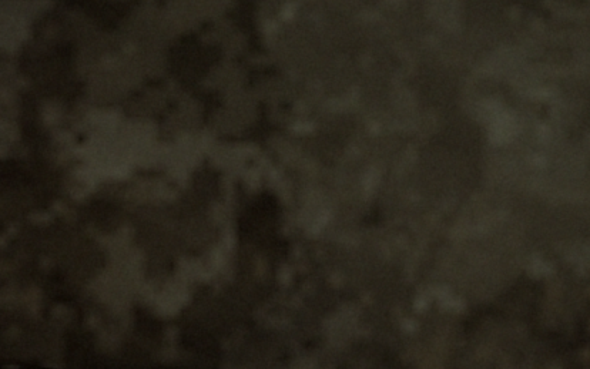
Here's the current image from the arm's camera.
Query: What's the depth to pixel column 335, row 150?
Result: 19.6 centimeters
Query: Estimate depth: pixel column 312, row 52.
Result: 20.2 centimeters
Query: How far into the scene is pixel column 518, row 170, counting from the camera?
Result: 19.4 centimeters
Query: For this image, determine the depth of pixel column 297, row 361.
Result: 18.7 centimeters
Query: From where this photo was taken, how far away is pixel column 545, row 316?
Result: 18.8 centimeters
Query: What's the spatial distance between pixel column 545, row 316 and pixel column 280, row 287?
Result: 4.9 centimeters
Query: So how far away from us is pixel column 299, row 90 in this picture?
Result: 20.0 centimeters
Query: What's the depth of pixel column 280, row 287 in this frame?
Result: 19.0 centimeters
